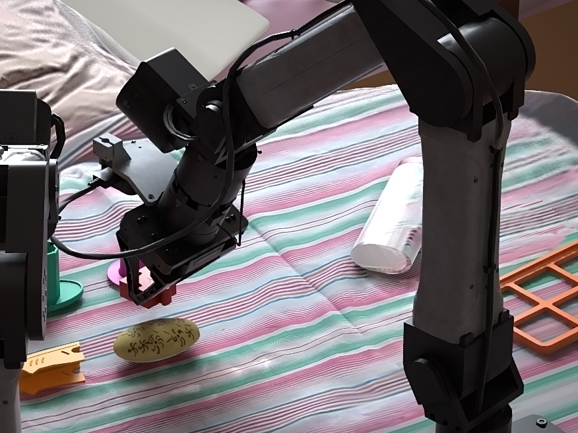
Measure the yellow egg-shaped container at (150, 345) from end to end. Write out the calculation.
True span ≈ 8.0 cm
Opposite edges: (113, 350), (198, 329)
Span in pixels = √((198 - 113)² + (350 - 329)²) = 88 px
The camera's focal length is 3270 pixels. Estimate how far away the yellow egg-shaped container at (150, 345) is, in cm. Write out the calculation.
Distance from the camera = focal length × true span / span in pixels = 3270 × 8.0 / 88 = 297.3 cm
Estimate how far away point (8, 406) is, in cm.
231.3
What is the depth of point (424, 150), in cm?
256.3
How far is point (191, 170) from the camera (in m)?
2.762
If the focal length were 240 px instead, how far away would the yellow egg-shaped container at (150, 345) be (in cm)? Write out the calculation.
Distance from the camera = focal length × true span / span in pixels = 240 × 8.0 / 88 = 21.8 cm
